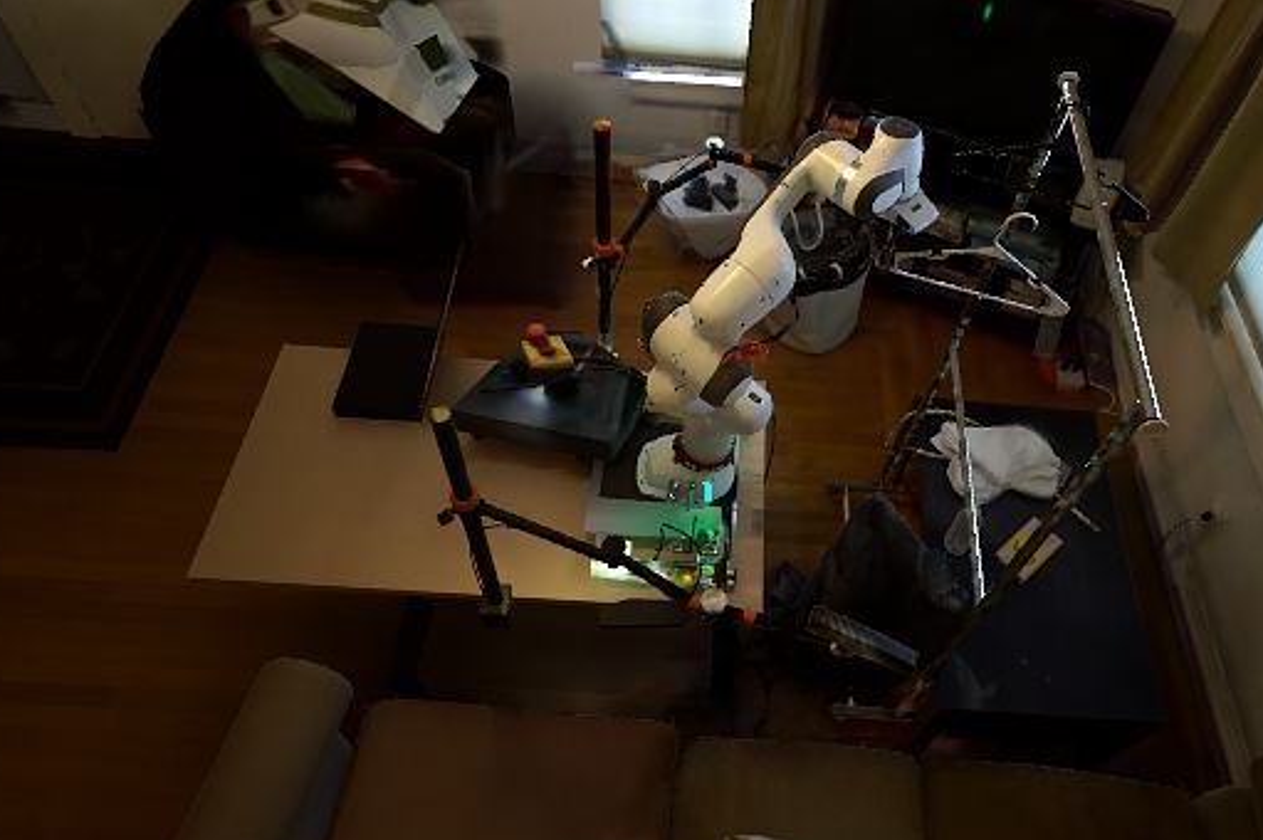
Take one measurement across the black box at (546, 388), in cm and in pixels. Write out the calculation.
Actual size ≈ 37.7 cm
Edge pixels: (482, 376), (645, 407)
Size in the image = √((645 - 482)² + (407 - 376)²) = 166 px
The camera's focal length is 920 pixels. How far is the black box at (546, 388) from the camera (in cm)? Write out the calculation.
Distance from the camera = focal length × actual size / size in the image = 920 × 37.7 / 166 = 208.9 cm
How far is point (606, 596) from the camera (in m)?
1.994
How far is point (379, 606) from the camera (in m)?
2.652
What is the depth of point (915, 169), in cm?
157.5
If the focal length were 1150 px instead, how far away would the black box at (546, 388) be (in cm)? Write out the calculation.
Distance from the camera = focal length × actual size / size in the image = 1150 × 37.7 / 166 = 261.2 cm
